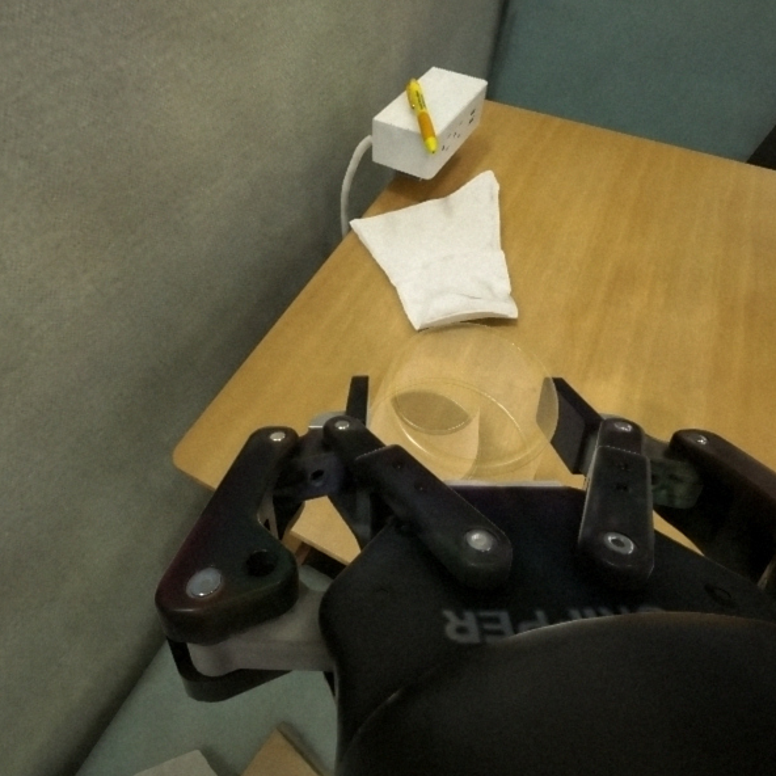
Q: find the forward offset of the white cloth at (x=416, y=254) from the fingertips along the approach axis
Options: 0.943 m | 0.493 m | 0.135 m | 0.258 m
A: 0.258 m
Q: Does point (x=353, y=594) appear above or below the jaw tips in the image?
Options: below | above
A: below
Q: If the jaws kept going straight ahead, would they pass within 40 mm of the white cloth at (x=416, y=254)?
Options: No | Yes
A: Yes
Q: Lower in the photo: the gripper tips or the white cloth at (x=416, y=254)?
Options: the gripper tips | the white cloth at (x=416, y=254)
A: the gripper tips
